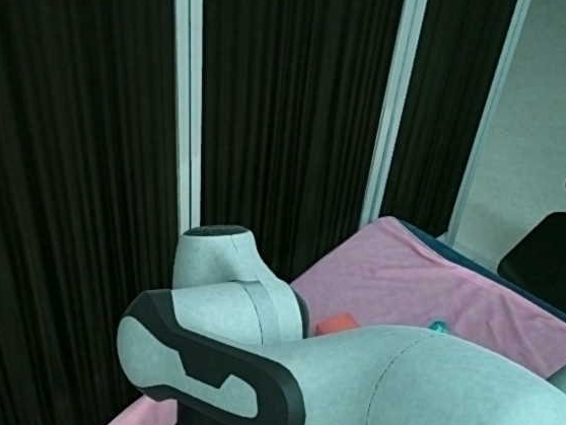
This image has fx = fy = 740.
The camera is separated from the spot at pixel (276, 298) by 690 millimetres.
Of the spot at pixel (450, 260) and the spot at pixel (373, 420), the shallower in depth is the spot at pixel (373, 420).
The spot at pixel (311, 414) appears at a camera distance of 499 millimetres.
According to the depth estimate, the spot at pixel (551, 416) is 403 millimetres from the camera.
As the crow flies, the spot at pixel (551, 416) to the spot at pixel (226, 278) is 385 millimetres.
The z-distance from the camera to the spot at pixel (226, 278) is 725 millimetres.
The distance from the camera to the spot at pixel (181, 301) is 654 millimetres.
